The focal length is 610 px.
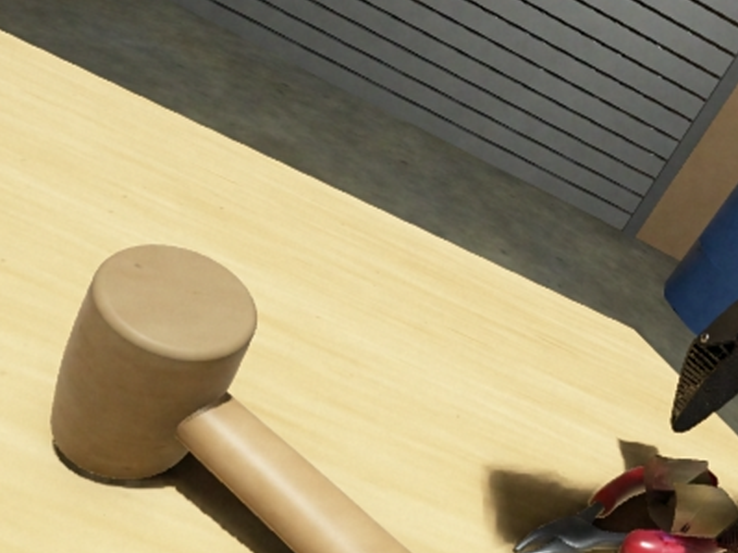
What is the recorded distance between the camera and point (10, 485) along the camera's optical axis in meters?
0.252

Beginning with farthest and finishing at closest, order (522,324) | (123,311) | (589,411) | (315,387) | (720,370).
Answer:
(522,324) → (589,411) → (315,387) → (720,370) → (123,311)

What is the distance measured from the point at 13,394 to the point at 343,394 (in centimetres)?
14.3

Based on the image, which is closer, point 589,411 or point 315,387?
point 315,387

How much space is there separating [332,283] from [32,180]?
18.0cm

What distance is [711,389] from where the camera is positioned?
29.0 centimetres

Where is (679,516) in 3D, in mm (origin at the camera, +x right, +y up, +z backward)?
(154, -120, -268)

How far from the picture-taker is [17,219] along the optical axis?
1.242 feet

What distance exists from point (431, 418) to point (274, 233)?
0.179 metres

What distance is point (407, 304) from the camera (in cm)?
42.4

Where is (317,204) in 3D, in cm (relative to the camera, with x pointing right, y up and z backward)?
(-3.5, 5.2, -49.5)

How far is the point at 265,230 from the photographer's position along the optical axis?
444mm

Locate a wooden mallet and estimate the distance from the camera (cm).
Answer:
(137, 402), 22.6 cm

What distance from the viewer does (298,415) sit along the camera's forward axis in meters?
0.317

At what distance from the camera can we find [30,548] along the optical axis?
234 mm

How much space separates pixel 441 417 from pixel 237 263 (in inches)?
6.31

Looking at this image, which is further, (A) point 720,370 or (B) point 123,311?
(A) point 720,370

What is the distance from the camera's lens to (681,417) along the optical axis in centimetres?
30.5
